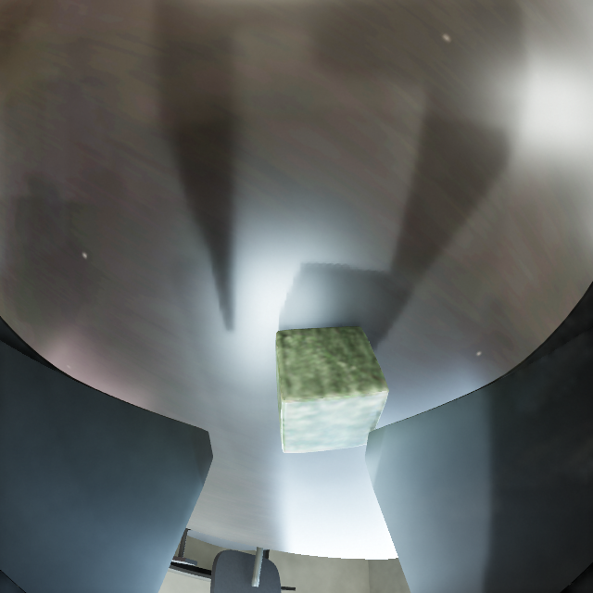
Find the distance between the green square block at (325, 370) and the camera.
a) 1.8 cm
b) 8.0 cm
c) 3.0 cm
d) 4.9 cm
b)

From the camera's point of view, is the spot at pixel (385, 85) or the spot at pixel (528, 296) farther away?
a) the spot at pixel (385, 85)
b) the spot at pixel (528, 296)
b)

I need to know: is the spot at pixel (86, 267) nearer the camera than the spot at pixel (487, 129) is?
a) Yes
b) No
b)

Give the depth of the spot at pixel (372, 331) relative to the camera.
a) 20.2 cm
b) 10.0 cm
b)

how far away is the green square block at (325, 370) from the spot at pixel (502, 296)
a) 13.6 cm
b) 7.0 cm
b)

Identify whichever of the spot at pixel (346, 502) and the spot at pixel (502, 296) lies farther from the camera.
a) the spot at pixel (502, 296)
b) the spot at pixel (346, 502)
b)

